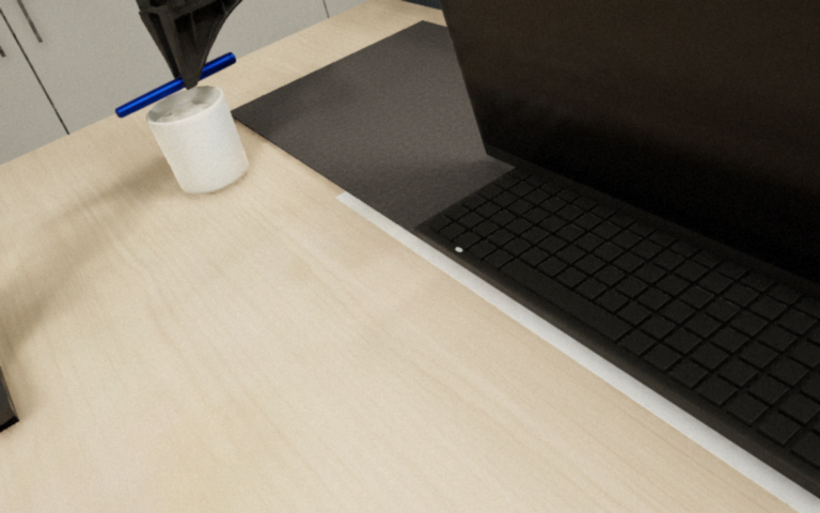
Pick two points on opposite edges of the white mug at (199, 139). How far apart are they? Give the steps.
Real span ≈ 8.0 cm
Edges: (165, 157), (234, 123)
Span in the image = √((234 - 165)² + (157 - 123)²) = 77 px
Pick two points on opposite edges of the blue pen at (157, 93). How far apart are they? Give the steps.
Real span ≈ 7.6 cm
Edges: (116, 115), (183, 81)
Span in the image = √((183 - 116)² + (115 - 81)²) = 75 px
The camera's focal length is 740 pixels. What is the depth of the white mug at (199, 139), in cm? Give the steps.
Depth = focal length × real span / span in the image = 740 × 8.0 / 77 = 76.9 cm
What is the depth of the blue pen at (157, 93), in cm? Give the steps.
Depth = focal length × real span / span in the image = 740 × 7.6 / 75 = 75.0 cm
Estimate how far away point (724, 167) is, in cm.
45.1
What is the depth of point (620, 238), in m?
0.55
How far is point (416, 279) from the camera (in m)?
0.59
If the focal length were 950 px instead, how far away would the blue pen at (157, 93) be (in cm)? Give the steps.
Depth = focal length × real span / span in the image = 950 × 7.6 / 75 = 96.3 cm
